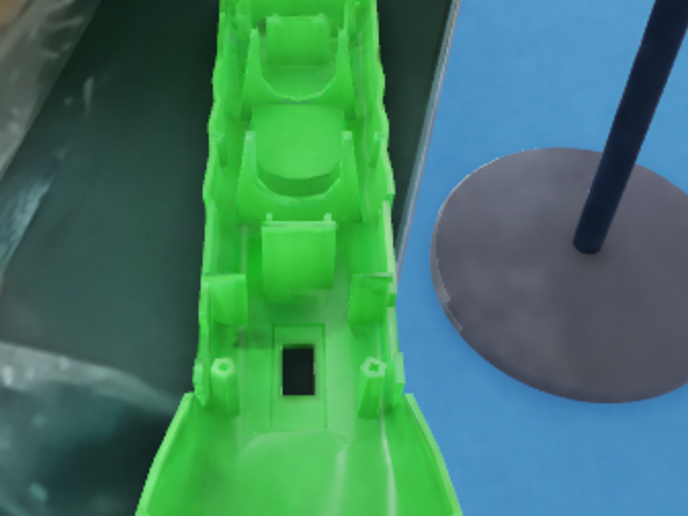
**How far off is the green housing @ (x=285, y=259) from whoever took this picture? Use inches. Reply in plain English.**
The distance from the camera to the green housing @ (x=285, y=259) is 8.0 inches.

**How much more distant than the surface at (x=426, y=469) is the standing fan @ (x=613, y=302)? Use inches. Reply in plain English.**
The difference in camera distance, the standing fan @ (x=613, y=302) minus the surface at (x=426, y=469), is 35.0 inches.

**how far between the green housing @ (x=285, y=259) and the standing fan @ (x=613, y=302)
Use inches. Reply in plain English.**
The Euclidean distance from the green housing @ (x=285, y=259) to the standing fan @ (x=613, y=302) measures 35.9 inches.

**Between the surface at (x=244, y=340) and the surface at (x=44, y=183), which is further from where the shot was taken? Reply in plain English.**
Of the two, the surface at (x=44, y=183) and the surface at (x=244, y=340), the farther is the surface at (x=44, y=183).

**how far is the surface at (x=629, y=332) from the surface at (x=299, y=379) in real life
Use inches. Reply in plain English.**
Between the surface at (x=299, y=379) and the surface at (x=629, y=332), the distance is 35.3 inches.

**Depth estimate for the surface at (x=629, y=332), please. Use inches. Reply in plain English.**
The depth of the surface at (x=629, y=332) is 41.3 inches.

